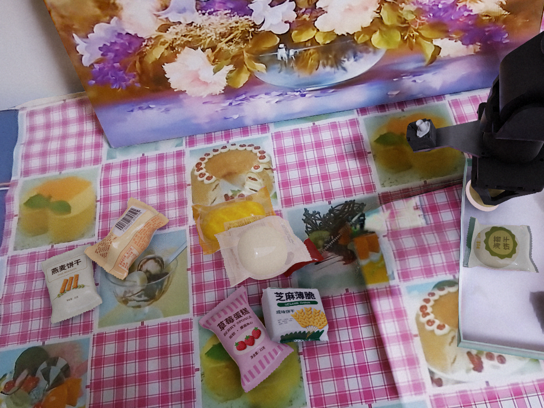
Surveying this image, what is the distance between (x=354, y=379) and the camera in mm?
592

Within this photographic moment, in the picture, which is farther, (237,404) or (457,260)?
(457,260)

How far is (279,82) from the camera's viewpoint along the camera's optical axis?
73.2cm

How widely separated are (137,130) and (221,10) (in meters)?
0.219

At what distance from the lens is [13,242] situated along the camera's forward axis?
2.437ft

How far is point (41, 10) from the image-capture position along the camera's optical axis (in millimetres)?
754

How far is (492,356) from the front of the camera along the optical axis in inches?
22.91

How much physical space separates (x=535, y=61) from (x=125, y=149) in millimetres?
559

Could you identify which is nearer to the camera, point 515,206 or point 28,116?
point 515,206

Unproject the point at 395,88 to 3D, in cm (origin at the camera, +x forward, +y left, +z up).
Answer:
(74.8, -17.1, 15.9)

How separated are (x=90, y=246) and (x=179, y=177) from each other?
153 millimetres

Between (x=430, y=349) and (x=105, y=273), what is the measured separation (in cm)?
40.9

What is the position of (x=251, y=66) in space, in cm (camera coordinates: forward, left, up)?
(71.4, 2.8, 18.2)

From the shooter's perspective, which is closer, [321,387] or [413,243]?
[321,387]

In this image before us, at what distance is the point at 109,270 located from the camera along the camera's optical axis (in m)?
0.679

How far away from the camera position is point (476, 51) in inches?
28.10

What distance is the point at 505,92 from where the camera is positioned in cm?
48.3
